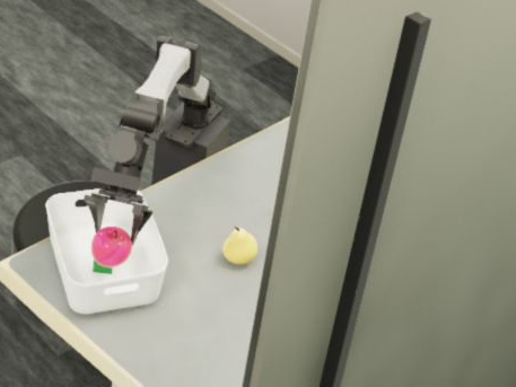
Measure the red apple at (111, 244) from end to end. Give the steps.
Real size: about 8.0 cm
Endpoints: (111, 226), (111, 267)
Size in the image = 267 - 226 = 41 px
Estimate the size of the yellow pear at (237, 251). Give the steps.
Real size: about 7.2 cm
Endpoints: (231, 262), (249, 233)
Size in the image = sqrt((249 - 231)^2 + (262 - 233)^2) = 34 px
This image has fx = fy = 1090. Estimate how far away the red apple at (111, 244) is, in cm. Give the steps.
Depth = focal length * real size / size in the image = 1090 * 8.0 / 41 = 212.7 cm
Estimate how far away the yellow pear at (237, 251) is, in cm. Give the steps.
Depth = focal length * real size / size in the image = 1090 * 7.2 / 34 = 230.8 cm
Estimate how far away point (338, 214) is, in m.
1.504
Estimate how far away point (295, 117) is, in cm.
133.3
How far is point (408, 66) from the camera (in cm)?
139.9
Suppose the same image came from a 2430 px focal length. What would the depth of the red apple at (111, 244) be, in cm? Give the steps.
Depth = focal length * real size / size in the image = 2430 * 8.0 / 41 = 474.1 cm
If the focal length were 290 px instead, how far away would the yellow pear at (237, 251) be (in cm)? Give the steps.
Depth = focal length * real size / size in the image = 290 * 7.2 / 34 = 61.4 cm
